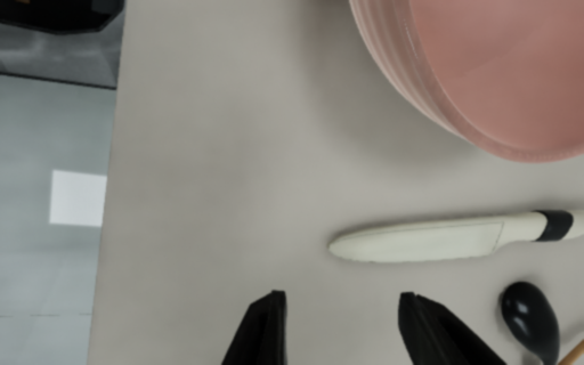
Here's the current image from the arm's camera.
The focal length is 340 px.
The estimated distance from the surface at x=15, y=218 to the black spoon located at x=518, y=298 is 1036 mm.
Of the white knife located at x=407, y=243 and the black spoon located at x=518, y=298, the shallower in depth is the white knife.
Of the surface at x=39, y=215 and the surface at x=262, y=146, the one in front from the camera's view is the surface at x=262, y=146.
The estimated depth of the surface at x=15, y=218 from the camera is 844 mm.
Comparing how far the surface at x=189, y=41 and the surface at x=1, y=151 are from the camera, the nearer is the surface at x=189, y=41.
